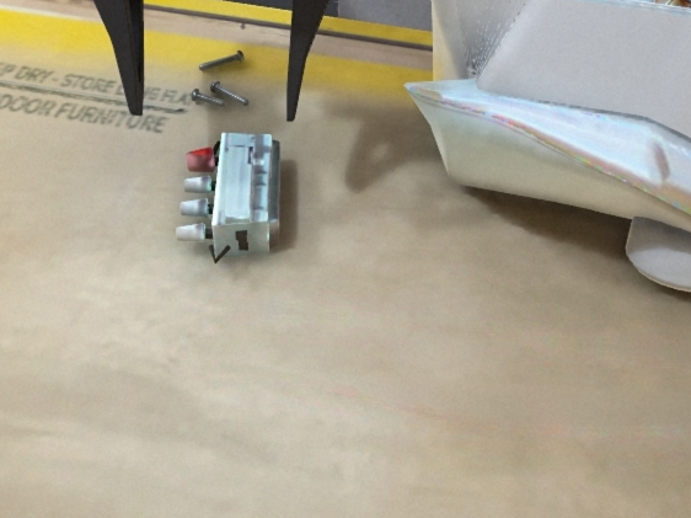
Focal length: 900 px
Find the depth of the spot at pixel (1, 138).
19.3 in.
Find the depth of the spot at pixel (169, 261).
17.5 in.
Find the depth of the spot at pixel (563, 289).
17.5 in.
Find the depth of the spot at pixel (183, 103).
20.2 in.
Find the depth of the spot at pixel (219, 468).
14.9 in.
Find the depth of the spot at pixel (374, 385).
16.0 in.
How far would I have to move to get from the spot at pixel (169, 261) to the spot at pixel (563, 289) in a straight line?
7.6 in.
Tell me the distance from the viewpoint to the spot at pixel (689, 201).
14.8 in.
